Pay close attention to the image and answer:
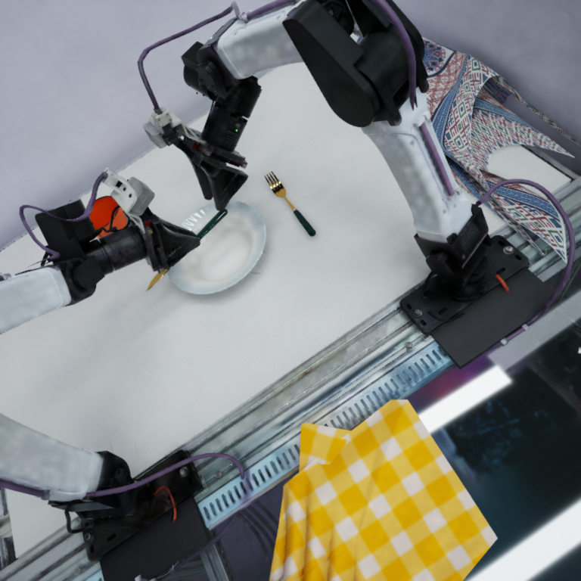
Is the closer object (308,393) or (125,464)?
(125,464)

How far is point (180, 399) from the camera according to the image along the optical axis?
0.750 m

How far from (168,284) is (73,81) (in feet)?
1.613

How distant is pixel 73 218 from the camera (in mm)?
630

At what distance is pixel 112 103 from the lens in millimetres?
1005

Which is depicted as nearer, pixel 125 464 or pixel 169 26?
pixel 125 464

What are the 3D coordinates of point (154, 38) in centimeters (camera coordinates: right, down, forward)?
(-29.8, -55.3, 95.3)

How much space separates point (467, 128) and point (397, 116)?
1.346 feet

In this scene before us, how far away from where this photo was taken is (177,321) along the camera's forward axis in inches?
32.59

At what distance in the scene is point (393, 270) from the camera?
0.745m

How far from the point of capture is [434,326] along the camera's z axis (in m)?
0.667

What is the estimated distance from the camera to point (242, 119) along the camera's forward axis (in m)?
0.671

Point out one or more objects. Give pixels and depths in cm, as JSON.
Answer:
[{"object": "fork", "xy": [301, 218], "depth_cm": 84.2}]

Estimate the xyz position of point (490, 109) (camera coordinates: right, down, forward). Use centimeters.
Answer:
(38.2, -34.6, 83.0)

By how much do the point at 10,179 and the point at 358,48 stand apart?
3.074 feet

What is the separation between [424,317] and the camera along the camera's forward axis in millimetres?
679

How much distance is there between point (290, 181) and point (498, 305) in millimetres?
473

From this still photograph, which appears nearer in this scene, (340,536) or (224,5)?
(340,536)
